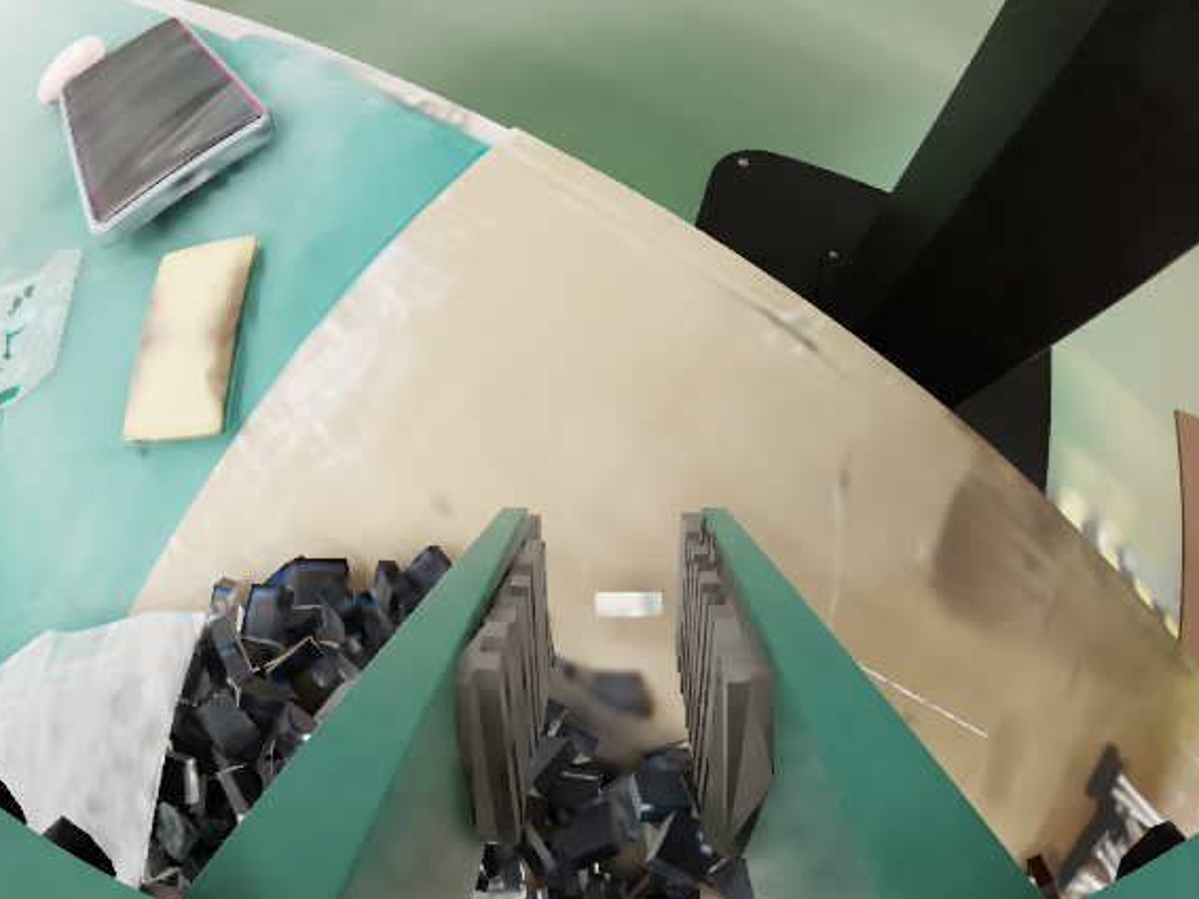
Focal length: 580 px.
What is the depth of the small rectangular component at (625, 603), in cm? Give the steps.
True span ~ 1.3 cm
Edges: (596, 603), (661, 603)
Span in pixels = 661 - 596 = 65 px
Depth = focal length * true span / span in pixels = 580 * 1.3 / 65 = 11.6 cm
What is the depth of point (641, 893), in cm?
9.8
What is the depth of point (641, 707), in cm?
11.4
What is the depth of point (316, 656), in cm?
10.3
